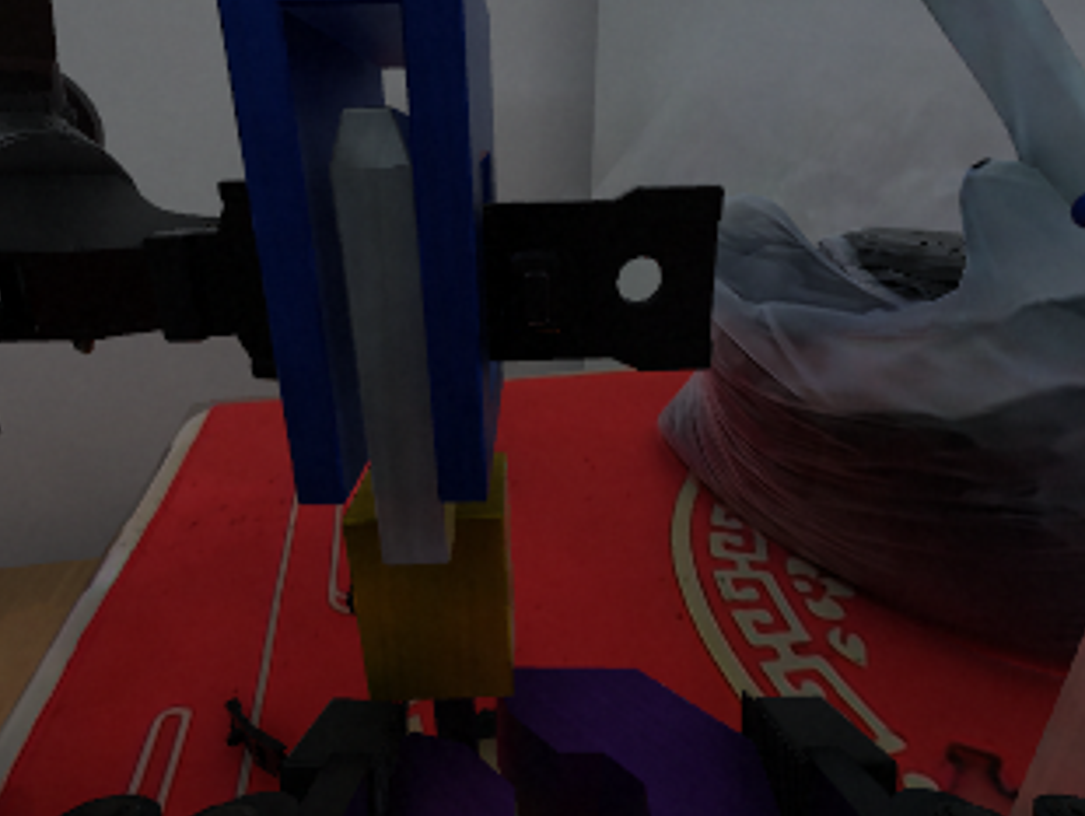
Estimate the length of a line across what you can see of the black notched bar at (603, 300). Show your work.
True span ≈ 1.4 cm
Opposite edges: (603, 199), (603, 357)
Span in the image = 357 - 199 = 158 px
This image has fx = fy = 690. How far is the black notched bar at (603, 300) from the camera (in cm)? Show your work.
Distance = focal length · true span / span in the image = 690 · 1.4 / 158 = 6.1 cm
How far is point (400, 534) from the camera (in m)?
0.06
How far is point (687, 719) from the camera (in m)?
0.08
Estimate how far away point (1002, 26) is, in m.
0.21
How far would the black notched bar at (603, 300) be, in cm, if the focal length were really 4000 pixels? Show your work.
Distance = focal length · true span / span in the image = 4000 · 1.4 / 158 = 35.4 cm
